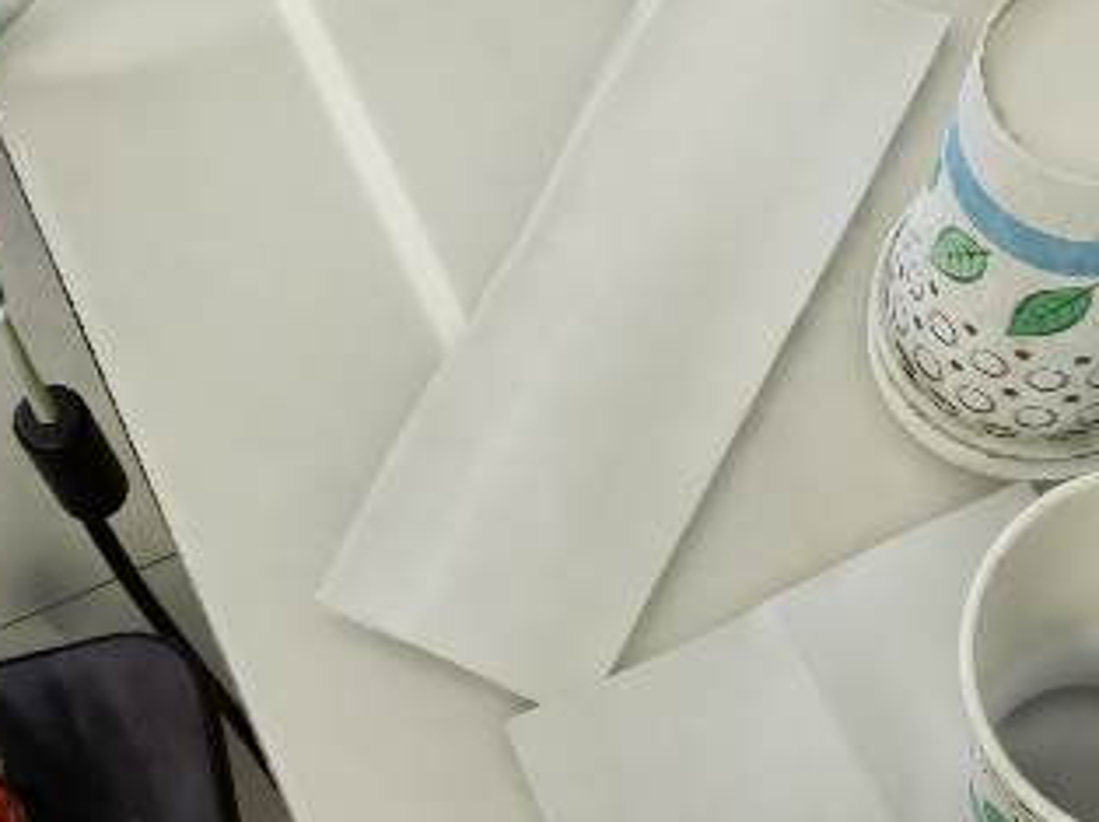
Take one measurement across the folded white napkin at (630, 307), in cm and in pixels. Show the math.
Actual size ≈ 8.0 cm
Endpoints: (511, 245), (762, 377)
Size in the image = √((762 − 511)² + (377 − 245)²) = 284 px
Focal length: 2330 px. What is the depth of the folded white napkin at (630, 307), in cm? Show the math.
Distance from the camera = focal length × actual size ÷ size in the image = 2330 × 8.0 ÷ 284 = 65.6 cm
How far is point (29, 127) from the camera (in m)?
0.667
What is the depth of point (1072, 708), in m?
0.597
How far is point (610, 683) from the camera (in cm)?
60.6
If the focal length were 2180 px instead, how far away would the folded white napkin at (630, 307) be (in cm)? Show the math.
Distance from the camera = focal length × actual size ÷ size in the image = 2180 × 8.0 ÷ 284 = 61.4 cm
